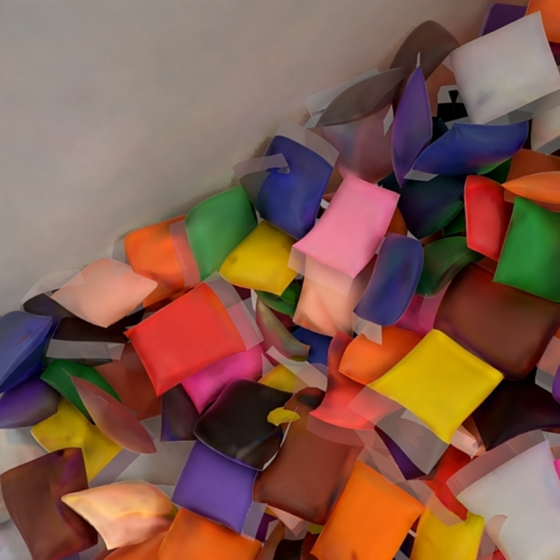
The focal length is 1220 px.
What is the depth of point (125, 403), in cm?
77.9
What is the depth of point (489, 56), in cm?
69.1
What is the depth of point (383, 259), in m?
0.690
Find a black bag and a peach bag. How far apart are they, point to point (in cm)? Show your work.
Black bag: pixel (248, 432), depth: about 69.8 cm
Peach bag: pixel (142, 512), depth: about 73.1 cm
Offset in the image plane: about 8.3 cm
Depth offset = 73.1 - 69.8 = 3.3 cm
Straight-line distance = sqrt(offset in the image plane^2 + depth offset^2) = sqrt(8.3^2 + 3.3^2) = 8.9 cm
